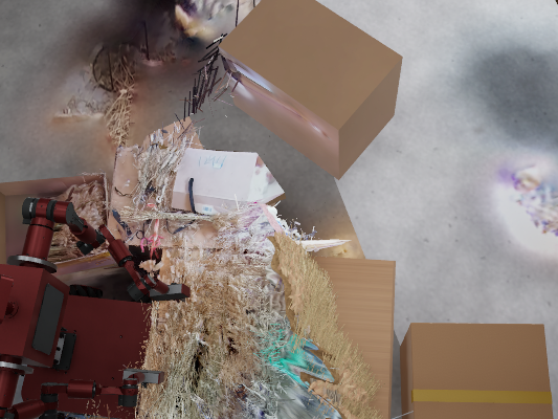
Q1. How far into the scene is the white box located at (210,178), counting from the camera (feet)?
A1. about 11.2 feet

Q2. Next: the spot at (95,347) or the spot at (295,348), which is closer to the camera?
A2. the spot at (295,348)

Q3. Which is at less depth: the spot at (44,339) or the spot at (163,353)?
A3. the spot at (44,339)

